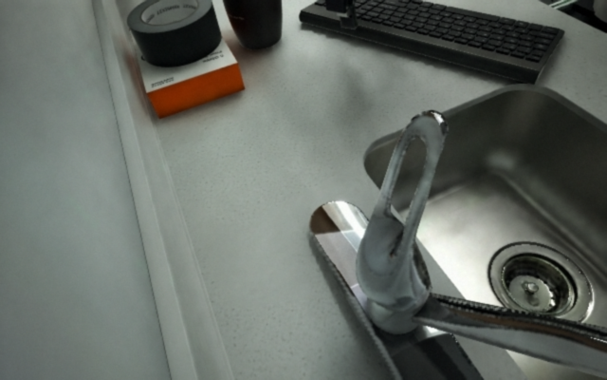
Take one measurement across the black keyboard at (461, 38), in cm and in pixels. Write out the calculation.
Physical size: about 36.4 cm
Opposite edges: (306, 7), (549, 57)
Size in the image = sqrt((549 - 306)^2 + (57 - 7)^2) = 248 px
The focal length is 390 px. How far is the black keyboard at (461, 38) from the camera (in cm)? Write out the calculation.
Distance = focal length * physical size / size in the image = 390 * 36.4 / 248 = 57.2 cm
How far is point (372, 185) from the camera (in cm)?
41.5
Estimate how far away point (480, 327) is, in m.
0.24
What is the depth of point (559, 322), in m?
0.21
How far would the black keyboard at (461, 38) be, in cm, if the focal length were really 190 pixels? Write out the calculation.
Distance = focal length * physical size / size in the image = 190 * 36.4 / 248 = 27.9 cm
